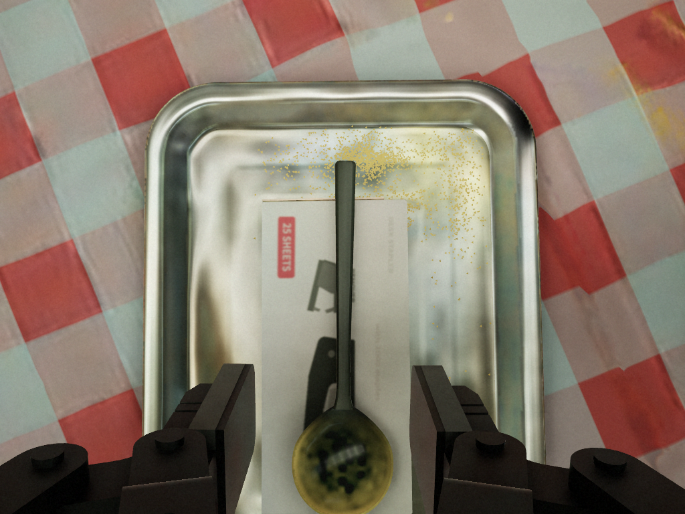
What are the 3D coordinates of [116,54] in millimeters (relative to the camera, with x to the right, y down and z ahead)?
(-112, -100, 322)

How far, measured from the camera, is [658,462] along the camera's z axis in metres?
0.313

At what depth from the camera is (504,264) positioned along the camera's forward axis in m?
0.309

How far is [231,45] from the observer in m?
0.323

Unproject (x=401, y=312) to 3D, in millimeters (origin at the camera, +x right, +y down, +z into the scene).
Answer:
(23, 22, 258)

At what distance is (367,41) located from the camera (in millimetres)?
322

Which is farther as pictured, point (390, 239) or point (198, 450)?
point (390, 239)

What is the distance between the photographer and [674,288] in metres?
0.316

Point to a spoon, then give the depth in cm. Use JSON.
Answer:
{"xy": [341, 436], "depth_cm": 25.5}

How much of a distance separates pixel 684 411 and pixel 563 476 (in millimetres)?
239

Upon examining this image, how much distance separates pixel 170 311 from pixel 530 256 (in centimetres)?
16.8

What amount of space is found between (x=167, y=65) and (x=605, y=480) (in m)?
0.286

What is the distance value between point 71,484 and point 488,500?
6.4 centimetres

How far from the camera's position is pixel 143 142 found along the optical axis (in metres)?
0.321

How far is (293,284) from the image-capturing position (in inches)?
10.16

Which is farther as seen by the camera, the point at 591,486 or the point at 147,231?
the point at 147,231

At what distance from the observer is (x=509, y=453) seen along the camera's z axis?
109mm

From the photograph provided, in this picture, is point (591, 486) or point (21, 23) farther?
point (21, 23)
